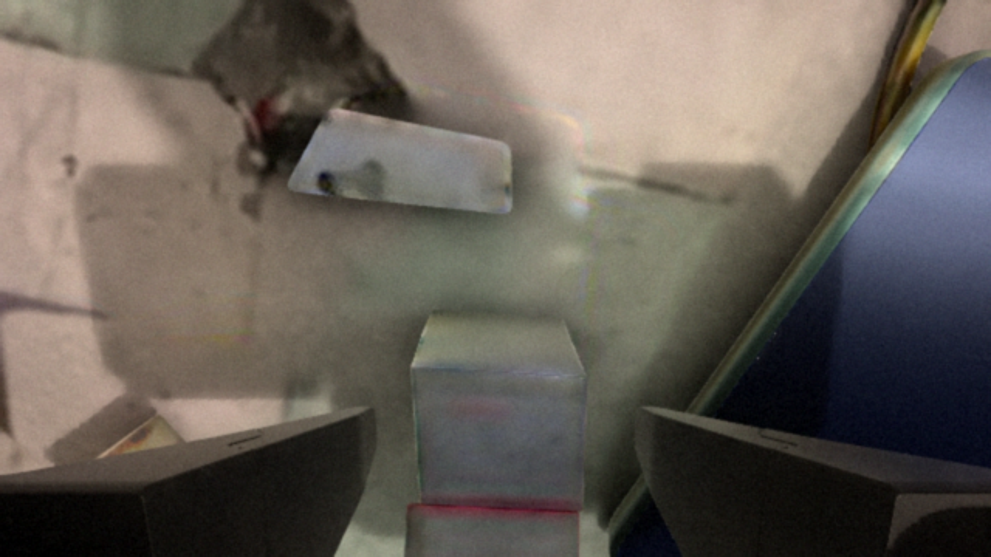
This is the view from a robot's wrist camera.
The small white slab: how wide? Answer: 0.7 inches
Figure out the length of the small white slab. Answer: 1.9 inches
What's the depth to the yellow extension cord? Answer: 5.3 inches
